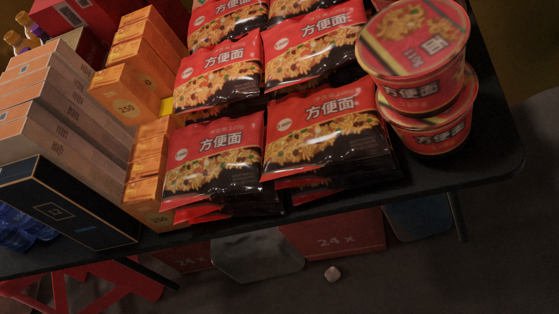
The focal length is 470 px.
Prompt: Is it more than 0.4 meters from the camera to the long carton at (13, 138)?
Response: Yep

Prompt: How far away from the viewer does the noodle tub at (447, 139) sit? Give it in m. Round it.
Response: 0.65

Prompt: Compute the depth of the noodle packet at (211, 83) in camera coordinates. Give it in m. Round it.
Response: 0.78

Prompt: What's the camera's distance to the dark blue gift box at (72, 215)? Give it in m. Round it.
Response: 0.77

Prompt: Work out how far the spot at pixel (154, 83) is from the camera's viewpoint. Give it in m. Round it.
Response: 0.85

Prompt: Out of the spot at pixel (445, 101) and the spot at pixel (184, 258), which is closer in?
Response: spot at pixel (445, 101)

